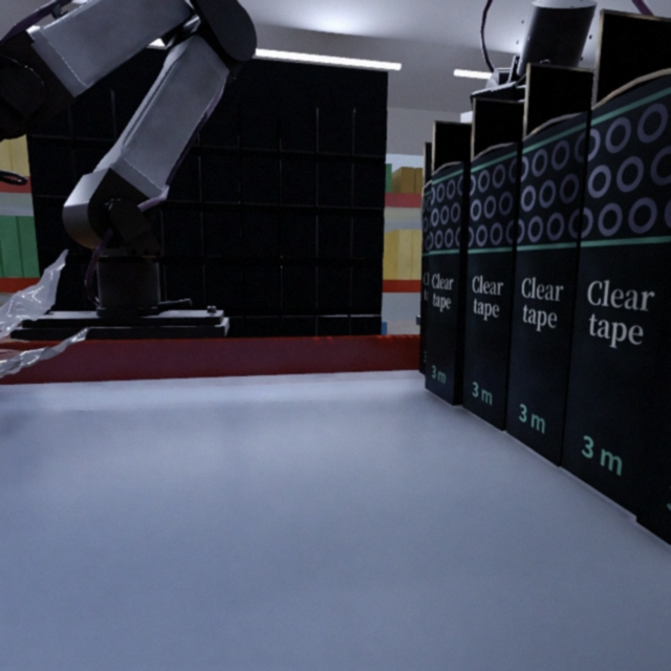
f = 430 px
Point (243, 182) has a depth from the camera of 1455 mm.
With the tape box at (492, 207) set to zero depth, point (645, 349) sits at -69 mm.
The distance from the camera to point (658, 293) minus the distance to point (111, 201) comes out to -306 mm.
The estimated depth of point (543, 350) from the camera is 161 mm.
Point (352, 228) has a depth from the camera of 1550 mm.
